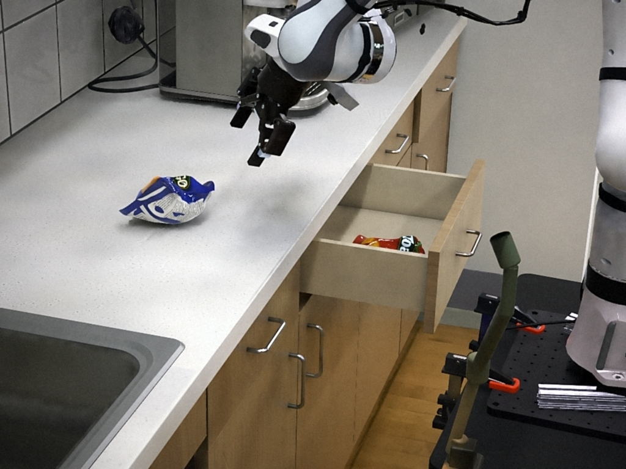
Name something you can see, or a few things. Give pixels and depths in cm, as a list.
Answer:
- cabinet door (254, 447): 207.2 cm
- blue snack bag (161, 192): 200.2 cm

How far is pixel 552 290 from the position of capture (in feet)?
6.915

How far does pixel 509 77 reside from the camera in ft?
10.933

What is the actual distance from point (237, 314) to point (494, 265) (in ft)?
6.093

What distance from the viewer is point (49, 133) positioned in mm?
2421

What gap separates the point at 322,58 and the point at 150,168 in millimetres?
629

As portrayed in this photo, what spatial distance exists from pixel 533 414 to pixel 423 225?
2.561ft

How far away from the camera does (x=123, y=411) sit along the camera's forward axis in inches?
61.64

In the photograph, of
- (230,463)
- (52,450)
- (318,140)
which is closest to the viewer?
(52,450)

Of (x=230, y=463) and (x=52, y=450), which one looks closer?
(x=52, y=450)

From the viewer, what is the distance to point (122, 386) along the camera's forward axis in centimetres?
172.5

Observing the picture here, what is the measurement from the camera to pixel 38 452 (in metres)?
1.709

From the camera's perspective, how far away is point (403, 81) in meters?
2.752

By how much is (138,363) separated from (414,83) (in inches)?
49.33

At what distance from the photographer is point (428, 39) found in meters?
3.041

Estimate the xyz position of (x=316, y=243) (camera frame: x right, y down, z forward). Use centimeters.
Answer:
(0.7, 1.5, 219.0)

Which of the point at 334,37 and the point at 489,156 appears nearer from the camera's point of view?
the point at 334,37

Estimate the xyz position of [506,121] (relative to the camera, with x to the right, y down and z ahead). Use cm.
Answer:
(50.5, -29.5, 338.3)
